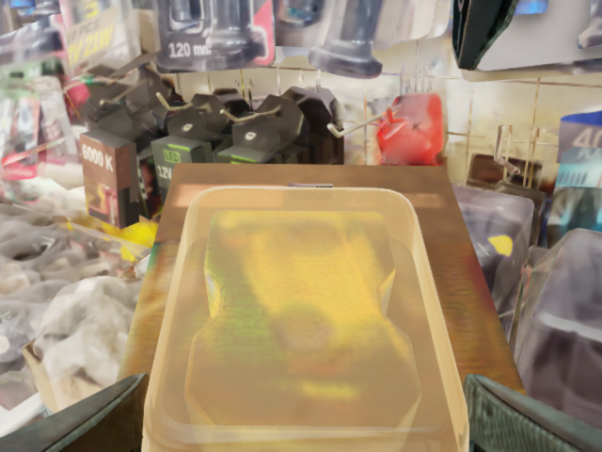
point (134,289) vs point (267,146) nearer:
point (267,146)
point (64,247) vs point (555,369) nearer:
point (555,369)
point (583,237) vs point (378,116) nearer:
point (583,237)
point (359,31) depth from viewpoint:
352 millimetres
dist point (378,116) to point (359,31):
89 millimetres
